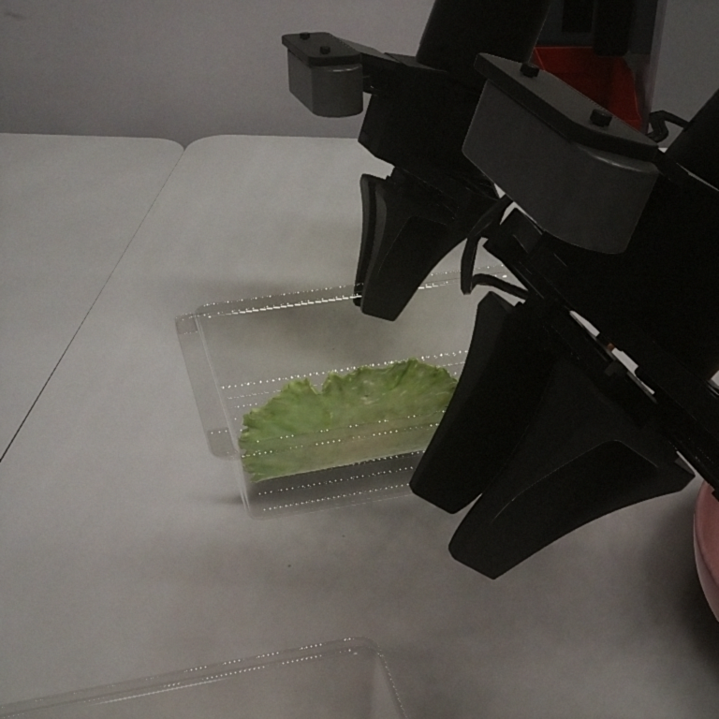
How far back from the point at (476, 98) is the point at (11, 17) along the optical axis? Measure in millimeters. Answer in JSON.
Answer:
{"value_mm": 321}
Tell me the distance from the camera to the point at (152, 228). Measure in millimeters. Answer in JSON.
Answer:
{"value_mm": 822}
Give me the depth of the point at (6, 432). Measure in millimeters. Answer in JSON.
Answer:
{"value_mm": 608}
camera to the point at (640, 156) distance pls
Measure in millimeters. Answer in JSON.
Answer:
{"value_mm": 284}
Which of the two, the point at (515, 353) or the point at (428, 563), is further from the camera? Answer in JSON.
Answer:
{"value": "point at (428, 563)"}
